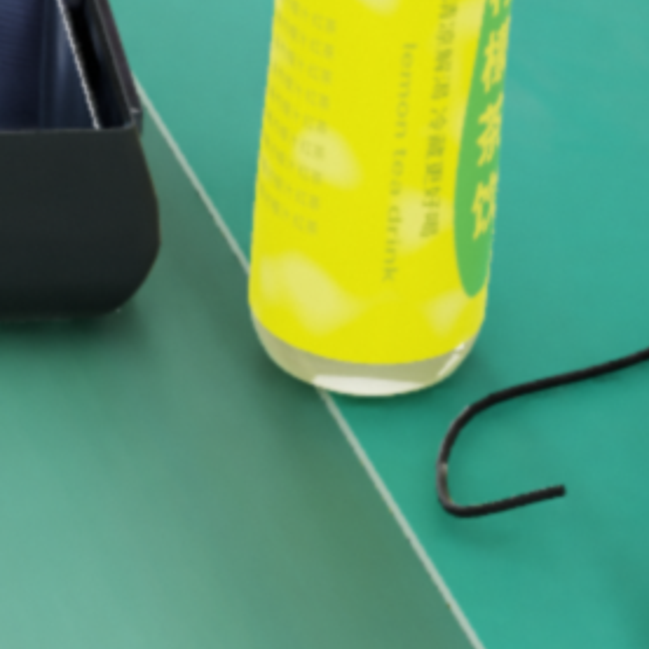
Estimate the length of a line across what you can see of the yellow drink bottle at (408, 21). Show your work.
Physical span ≈ 5.7 cm
Opposite edges: (274, 11), (508, 29)
Span in pixels = sqrt((508 - 274)^2 + (29 - 11)^2) = 235 px
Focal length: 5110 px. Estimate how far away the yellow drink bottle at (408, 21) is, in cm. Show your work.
Depth = focal length * physical span / span in pixels = 5110 * 5.7 / 235 = 123.9 cm
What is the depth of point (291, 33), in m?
1.249
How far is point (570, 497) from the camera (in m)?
1.263
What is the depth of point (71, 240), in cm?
129.2
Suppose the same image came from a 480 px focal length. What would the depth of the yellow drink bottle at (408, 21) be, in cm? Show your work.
Depth = focal length * physical span / span in pixels = 480 * 5.7 / 235 = 11.6 cm
